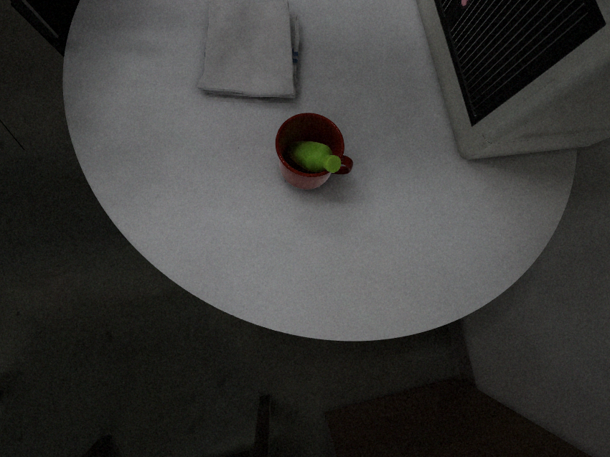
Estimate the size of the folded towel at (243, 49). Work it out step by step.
Real size ≈ 14.7 cm
Edges: (205, 47), (298, 53)
Apparent size = √((298 − 205)² + (53 − 47)²) = 93 px
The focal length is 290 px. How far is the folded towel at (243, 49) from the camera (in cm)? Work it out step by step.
Depth = focal length × real size / apparent size = 290 × 14.7 / 93 = 45.8 cm
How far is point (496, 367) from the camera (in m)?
0.943
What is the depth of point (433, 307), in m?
0.440
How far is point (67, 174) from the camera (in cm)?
107.6
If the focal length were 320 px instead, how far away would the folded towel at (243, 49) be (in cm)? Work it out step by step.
Depth = focal length × real size / apparent size = 320 × 14.7 / 93 = 50.6 cm
